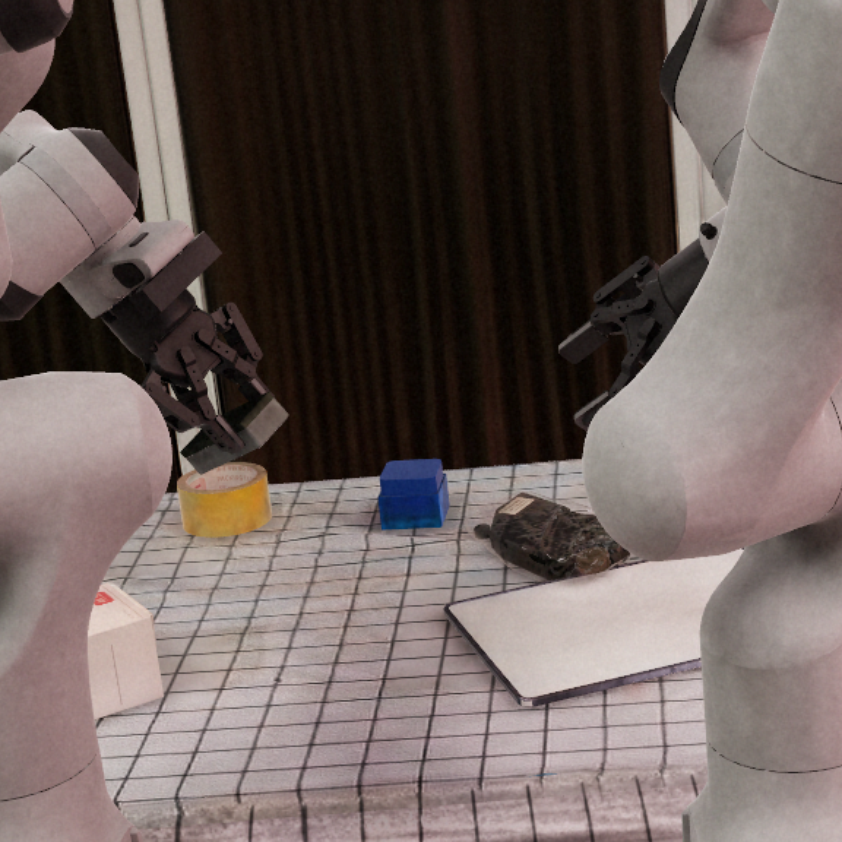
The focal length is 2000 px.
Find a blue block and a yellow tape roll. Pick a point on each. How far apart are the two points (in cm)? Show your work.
Blue block: at (414, 487), depth: about 202.9 cm
Yellow tape roll: at (224, 494), depth: about 205.3 cm
Gap in the image plane: about 19.7 cm
Depth gap = 205.3 - 202.9 = 2.4 cm
Distance = sqrt(gap in the image plane^2 + depth gap^2) = sqrt(19.7^2 + 2.4^2) = 19.8 cm
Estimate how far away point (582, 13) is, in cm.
234.5
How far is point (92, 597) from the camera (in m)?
1.244
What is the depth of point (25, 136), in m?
1.681
